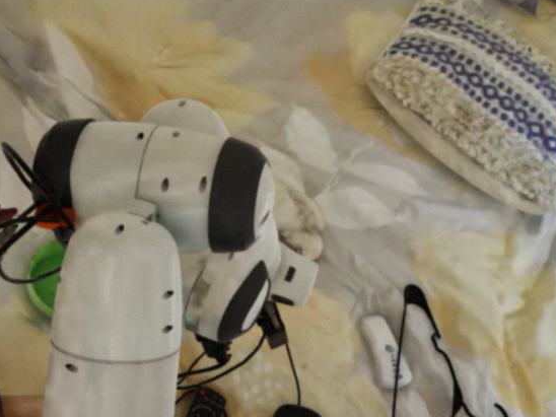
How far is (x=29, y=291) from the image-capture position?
5.418 ft

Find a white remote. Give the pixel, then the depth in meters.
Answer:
(386, 352), 1.916 meters

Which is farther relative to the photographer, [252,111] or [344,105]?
[344,105]

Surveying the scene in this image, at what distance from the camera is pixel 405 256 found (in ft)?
6.805

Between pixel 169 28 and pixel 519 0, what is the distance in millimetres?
955

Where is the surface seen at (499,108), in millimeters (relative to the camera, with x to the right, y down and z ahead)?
(453, -205, 2274)

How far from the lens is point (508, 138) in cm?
223.3

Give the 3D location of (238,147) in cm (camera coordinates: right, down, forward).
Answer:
(-3.4, -5.4, 98.8)

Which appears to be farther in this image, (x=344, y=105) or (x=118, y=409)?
(x=344, y=105)

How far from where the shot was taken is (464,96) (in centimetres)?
224.7

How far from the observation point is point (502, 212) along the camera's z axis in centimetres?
228.6

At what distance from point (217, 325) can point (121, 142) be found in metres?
0.418

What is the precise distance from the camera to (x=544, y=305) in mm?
2131

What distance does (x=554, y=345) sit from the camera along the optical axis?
2.075 meters

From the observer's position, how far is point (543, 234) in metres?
2.285

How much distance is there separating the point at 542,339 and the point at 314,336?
0.464m

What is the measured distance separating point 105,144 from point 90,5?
1.135 metres
